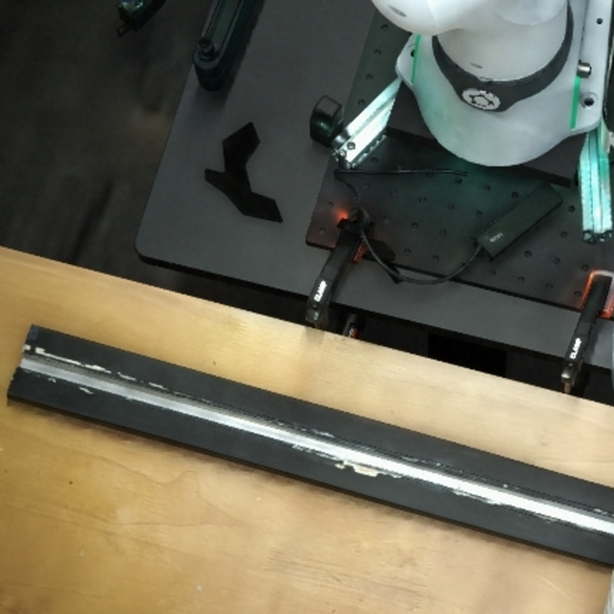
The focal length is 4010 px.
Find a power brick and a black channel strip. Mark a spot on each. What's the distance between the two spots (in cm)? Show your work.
Power brick: pixel (530, 203), depth: about 347.1 cm
Black channel strip: pixel (135, 404), depth: about 340.5 cm
Difference in the image plane: about 37.7 cm
Depth difference = 347.1 - 340.5 = 6.6 cm
Straight-line distance = sqrt(difference in the image plane^2 + depth difference^2) = sqrt(37.7^2 + 6.6^2) = 38.3 cm
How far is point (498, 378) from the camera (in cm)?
344.4
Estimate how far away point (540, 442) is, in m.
3.423
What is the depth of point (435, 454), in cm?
339.7
